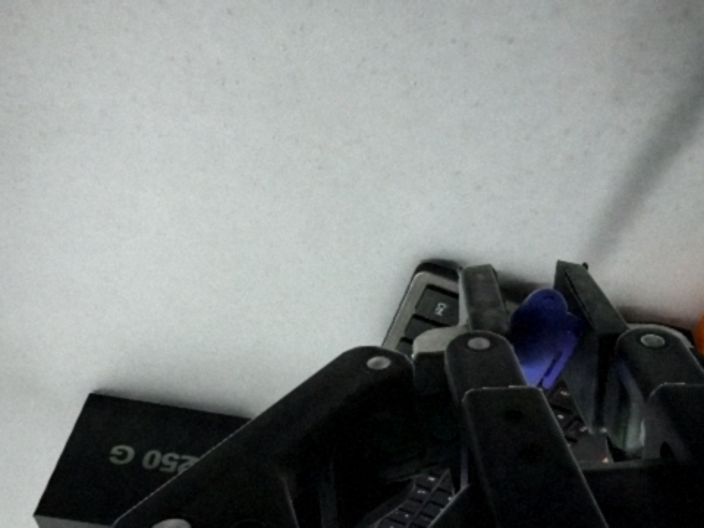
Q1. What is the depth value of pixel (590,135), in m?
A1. 0.253 m

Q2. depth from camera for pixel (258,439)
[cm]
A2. 10.2 cm

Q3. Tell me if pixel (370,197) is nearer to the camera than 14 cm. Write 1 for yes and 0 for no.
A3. 0

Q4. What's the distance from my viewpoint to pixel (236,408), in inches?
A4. 16.7 in

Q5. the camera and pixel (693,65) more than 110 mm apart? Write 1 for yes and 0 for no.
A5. 1

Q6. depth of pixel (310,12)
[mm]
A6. 235 mm

